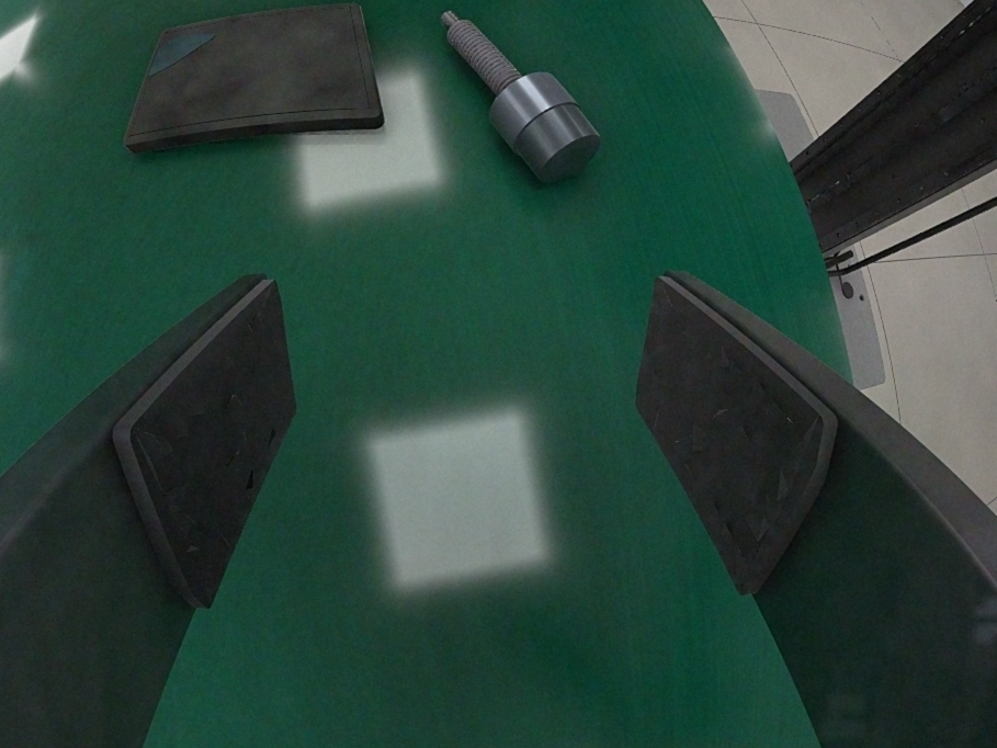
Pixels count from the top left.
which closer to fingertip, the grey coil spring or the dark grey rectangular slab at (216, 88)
The grey coil spring.
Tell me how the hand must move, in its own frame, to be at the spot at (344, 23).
Left: 0.050 meters; up: 0.091 meters; forward: 0.171 meters.
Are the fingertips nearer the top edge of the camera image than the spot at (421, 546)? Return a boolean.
True.
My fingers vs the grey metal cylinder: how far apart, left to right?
Right: 0.034 meters.
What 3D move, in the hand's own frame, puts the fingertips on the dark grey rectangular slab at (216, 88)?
Left: 0.107 meters; up: 0.064 meters; forward: 0.153 meters.
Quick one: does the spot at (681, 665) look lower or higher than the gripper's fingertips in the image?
Lower.
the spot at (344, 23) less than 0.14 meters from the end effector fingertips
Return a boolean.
False
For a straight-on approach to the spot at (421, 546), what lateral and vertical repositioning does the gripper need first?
Left: 0.011 meters; down: 0.102 meters.
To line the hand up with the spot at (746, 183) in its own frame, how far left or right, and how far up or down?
Right: 0.135 meters; up: 0.026 meters.
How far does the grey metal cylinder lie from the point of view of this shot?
About 0.157 meters.
